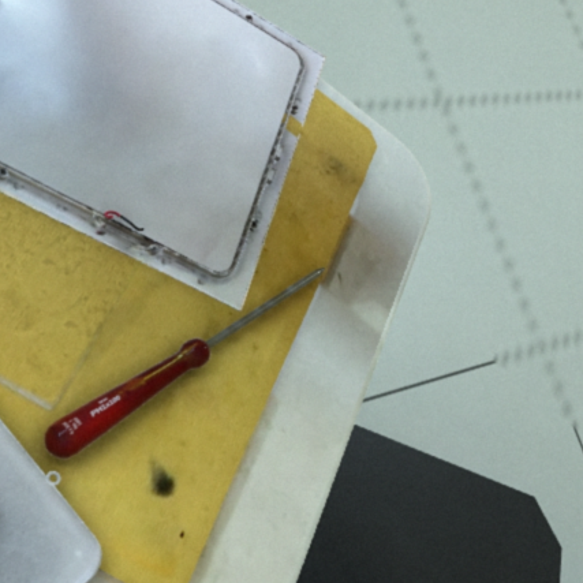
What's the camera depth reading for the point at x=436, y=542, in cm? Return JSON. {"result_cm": 102.6}
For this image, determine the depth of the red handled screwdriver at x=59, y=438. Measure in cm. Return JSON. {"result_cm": 34.4}
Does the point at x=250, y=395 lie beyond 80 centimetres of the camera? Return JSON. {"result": false}
